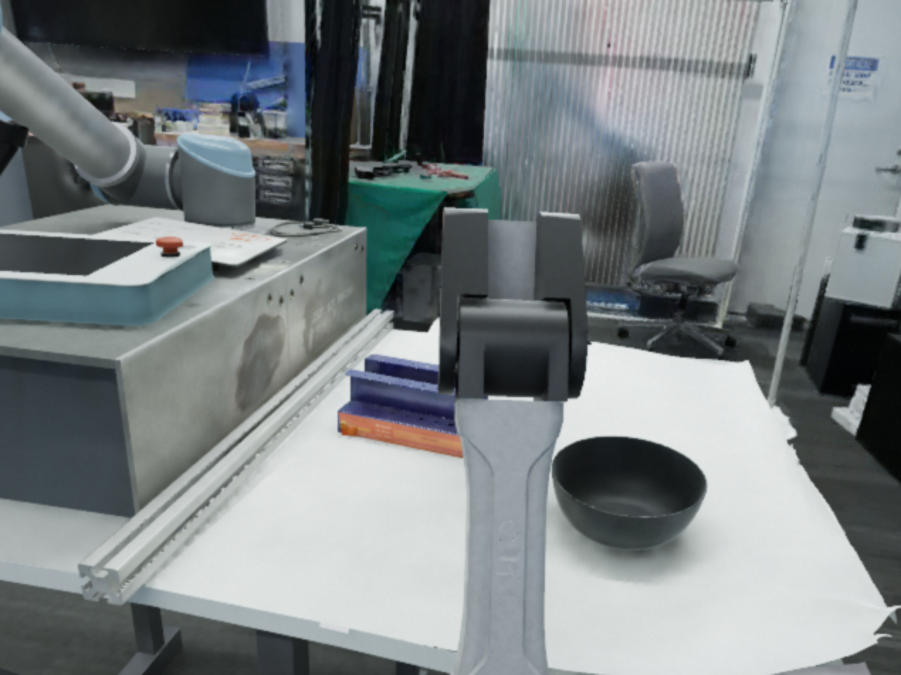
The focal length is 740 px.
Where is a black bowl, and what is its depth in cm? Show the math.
Pixel: (623, 489)
Edges: (555, 492), (706, 492)
Size in pixels = 706 − 555 = 151 px
True size ≈ 16.6 cm
Distance from the camera = focal length × true size ÷ size in pixels = 740 × 16.6 ÷ 151 = 81.4 cm
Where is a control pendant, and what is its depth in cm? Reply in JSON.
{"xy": [109, 275], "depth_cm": 78.7}
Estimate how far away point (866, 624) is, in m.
0.591
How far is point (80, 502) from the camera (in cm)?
80.1
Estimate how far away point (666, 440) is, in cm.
106.2
